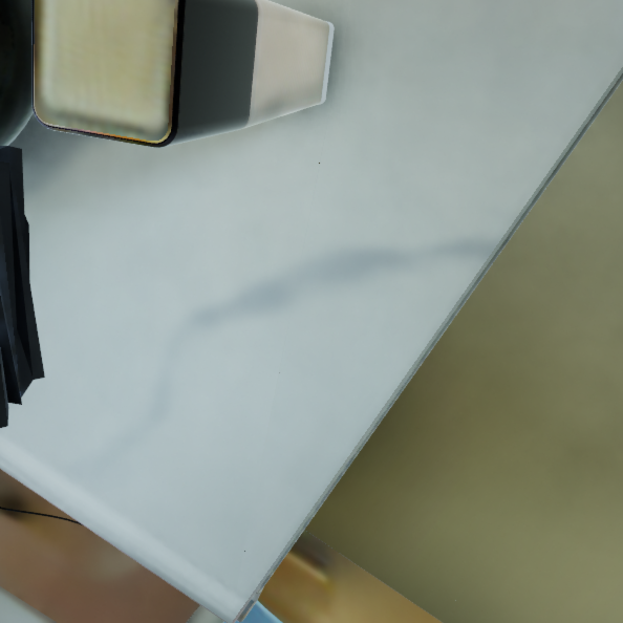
> Compute the displacement from the fingertips to the tapered block located at <286, 65> in the end-effector frame.
Move 1.9 centimeters to the left, 1.3 centimeters up and 12.7 centimeters forward.
> What about point <80, 73>, within 12 centimeters of the jaw tips? Answer yes or no.
yes
